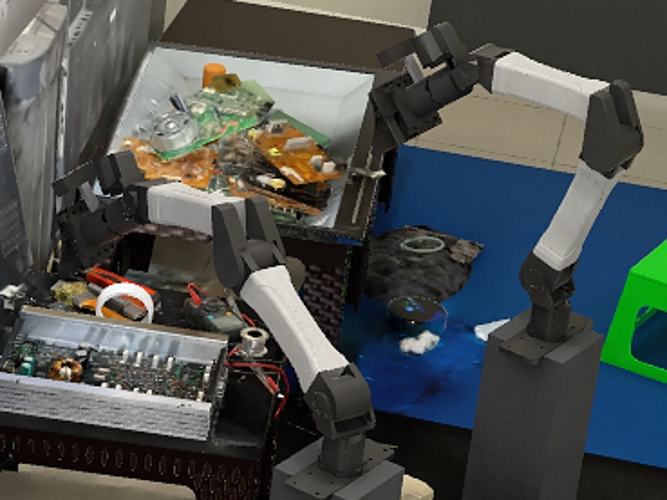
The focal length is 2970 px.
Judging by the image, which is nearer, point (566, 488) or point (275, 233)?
point (275, 233)

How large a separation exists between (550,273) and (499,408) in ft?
0.82

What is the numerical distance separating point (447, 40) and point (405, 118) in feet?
0.50

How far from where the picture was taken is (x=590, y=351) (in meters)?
4.84

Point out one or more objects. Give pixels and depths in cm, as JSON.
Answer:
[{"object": "silver amplifier chassis", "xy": [96, 376], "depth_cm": 448.6}, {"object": "white tape roll", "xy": [143, 293], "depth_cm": 461.6}, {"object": "orange circuit board", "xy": [279, 145], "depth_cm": 511.6}, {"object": "green circuit board", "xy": [226, 109], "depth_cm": 513.5}]

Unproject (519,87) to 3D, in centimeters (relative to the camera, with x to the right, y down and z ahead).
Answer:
(29.4, -25.7, 469.7)

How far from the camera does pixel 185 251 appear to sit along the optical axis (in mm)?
5829

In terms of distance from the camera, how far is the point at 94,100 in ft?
17.43

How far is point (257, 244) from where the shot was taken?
443.4cm

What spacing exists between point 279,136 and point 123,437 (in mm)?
907

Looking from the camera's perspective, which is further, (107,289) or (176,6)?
(176,6)

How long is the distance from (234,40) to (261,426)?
4.981 ft

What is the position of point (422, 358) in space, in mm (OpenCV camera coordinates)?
(165, 201, 5531)

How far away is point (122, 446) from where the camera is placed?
14.473 feet

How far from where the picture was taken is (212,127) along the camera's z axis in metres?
5.12

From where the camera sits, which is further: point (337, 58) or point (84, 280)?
point (337, 58)

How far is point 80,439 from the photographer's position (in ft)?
14.47

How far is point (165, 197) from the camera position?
454.2 cm
